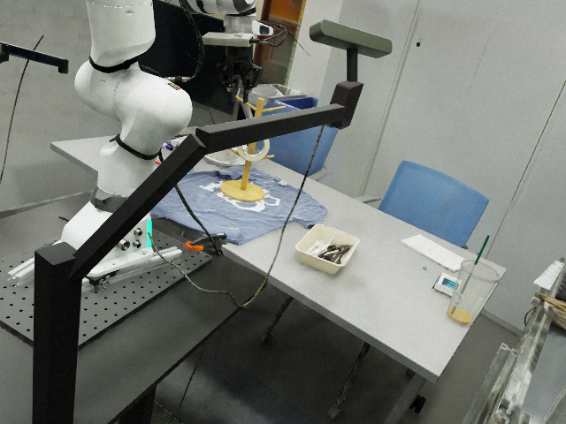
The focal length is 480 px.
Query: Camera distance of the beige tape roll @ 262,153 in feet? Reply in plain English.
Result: The beige tape roll @ 262,153 appears at a camera distance of 5.4 feet.
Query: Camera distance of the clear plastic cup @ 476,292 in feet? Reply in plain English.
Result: The clear plastic cup @ 476,292 appears at a camera distance of 4.0 feet.
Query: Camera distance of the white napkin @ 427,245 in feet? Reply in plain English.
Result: The white napkin @ 427,245 appears at a camera distance of 5.5 feet.
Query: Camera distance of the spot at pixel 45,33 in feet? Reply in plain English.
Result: The spot at pixel 45,33 appears at a camera distance of 7.0 feet.
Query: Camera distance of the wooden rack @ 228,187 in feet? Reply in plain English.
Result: The wooden rack @ 228,187 appears at a camera distance of 5.6 feet.
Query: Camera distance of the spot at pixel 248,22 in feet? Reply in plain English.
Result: The spot at pixel 248,22 appears at a camera distance of 4.1 feet.
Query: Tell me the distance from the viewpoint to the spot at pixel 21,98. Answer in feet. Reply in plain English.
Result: From where the picture was taken, the spot at pixel 21,98 is about 7.1 feet away.
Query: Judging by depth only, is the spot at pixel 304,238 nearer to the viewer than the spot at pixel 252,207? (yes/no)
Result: yes
